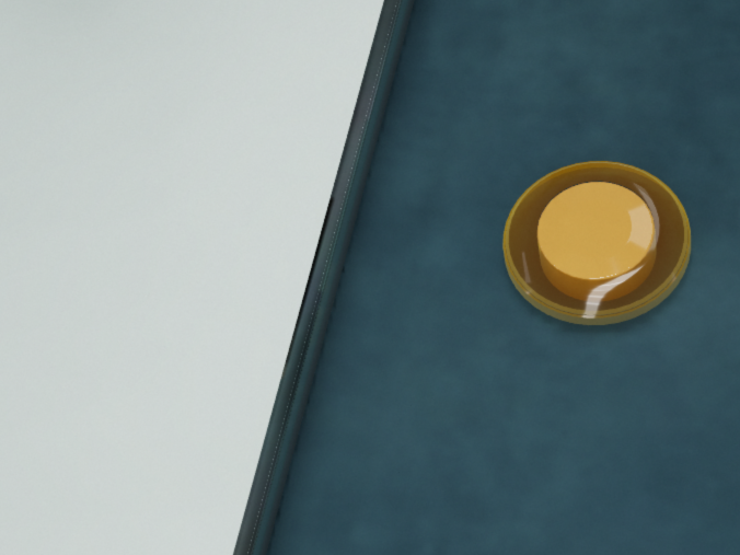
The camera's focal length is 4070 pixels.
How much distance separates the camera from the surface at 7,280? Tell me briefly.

Approximately 65.5cm.

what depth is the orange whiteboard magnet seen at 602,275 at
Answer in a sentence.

It's 64.7cm away.

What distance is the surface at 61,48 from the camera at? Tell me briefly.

Approximately 67.9cm.

